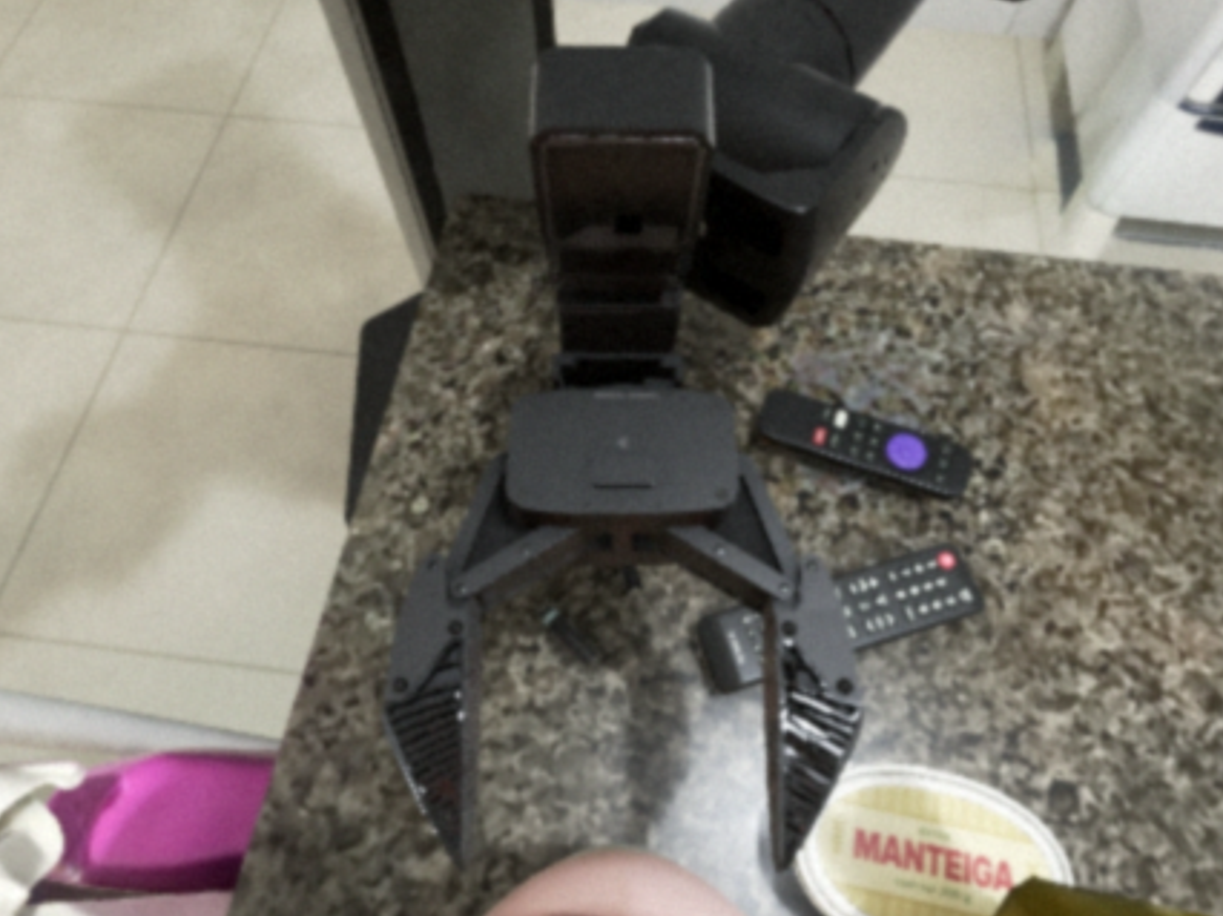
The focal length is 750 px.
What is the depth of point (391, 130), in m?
0.573
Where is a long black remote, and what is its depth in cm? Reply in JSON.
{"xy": [877, 607], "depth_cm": 42.9}
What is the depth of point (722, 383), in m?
0.516
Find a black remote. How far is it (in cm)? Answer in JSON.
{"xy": [920, 463], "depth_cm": 46.4}
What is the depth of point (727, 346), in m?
0.528
